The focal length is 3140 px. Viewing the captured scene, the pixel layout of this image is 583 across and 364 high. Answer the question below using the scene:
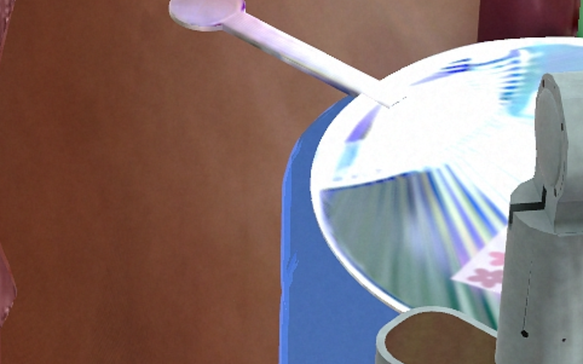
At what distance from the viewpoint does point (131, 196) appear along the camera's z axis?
2.09m

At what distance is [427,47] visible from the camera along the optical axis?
5.974 feet

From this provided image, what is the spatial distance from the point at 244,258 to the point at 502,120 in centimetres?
41.8

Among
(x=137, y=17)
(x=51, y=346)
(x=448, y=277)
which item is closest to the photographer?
(x=448, y=277)

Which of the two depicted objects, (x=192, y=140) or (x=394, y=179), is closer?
(x=394, y=179)

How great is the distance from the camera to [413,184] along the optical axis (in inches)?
62.95

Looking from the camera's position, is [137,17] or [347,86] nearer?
[347,86]

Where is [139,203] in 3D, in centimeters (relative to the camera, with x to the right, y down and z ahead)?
(-10.1, 1.4, 208.6)

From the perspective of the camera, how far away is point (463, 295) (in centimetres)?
152.8

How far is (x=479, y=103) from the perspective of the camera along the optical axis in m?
1.66

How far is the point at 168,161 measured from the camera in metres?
2.04

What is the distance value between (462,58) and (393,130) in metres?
0.08

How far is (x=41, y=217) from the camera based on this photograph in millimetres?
2173

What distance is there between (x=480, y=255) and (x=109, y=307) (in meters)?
0.65

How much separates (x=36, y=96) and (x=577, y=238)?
3.062 feet

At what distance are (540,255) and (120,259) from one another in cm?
92.1

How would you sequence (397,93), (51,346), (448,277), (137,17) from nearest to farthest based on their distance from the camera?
(448,277) < (397,93) < (137,17) < (51,346)

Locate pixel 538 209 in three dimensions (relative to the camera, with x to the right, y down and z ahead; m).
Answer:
(0.098, 0.011, 1.246)

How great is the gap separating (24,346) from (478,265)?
772 millimetres

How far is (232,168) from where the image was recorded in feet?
6.56

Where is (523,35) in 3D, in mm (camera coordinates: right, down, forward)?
(128, -81, 1740)

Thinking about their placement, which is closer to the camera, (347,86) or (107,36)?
(347,86)

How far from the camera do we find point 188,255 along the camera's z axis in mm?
2074
